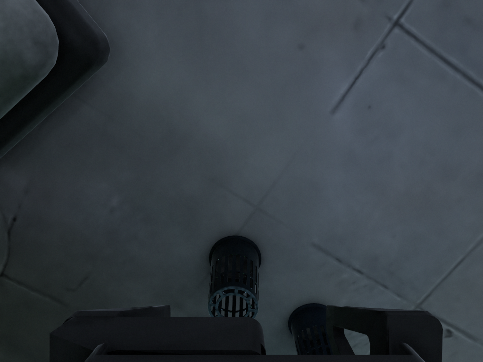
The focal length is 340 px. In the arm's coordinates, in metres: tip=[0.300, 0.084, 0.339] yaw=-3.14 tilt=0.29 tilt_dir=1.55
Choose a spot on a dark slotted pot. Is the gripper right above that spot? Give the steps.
Dark slotted pot: pixel (235, 287)
Going straight down, the gripper lands at: (245, 166)
Gap right in the image ~ -0.012 m
Gap up in the image ~ -0.117 m
Image right, in the arm's axes = (cos(yaw), sin(yaw)) = (cos(-3.14), sin(-3.14)) = (-1.000, -0.002)
Image up, in the arm's axes = (-sin(yaw), cos(yaw)) = (0.002, -1.000)
Move = gap right * image right + gap up * image up = -0.012 * (-1.000, -0.002) + (-0.117) * (0.002, -1.000) = (0.012, 0.117) m
Goal = tip + move = (0.300, 0.084) + (0.012, 0.117) = (0.312, 0.201) m
Length of the move = sqrt(0.012**2 + 0.117**2) = 0.118 m
Lined up (within 0.02 m)? 0.118 >= 0.02, so no
